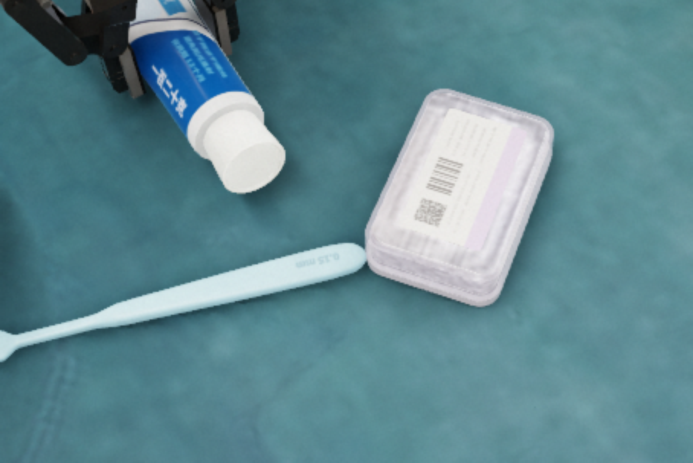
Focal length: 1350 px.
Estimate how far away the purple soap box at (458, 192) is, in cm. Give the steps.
Physical size ≈ 9.7 cm
Endpoints: (422, 288), (493, 102)
Apparent size = √((493 − 422)² + (288 − 102)²) = 199 px
Distance = focal length × physical size / apparent size = 1350 × 9.7 / 199 = 65.8 cm
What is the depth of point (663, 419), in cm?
58.0
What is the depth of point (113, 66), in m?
0.627
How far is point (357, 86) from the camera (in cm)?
67.2
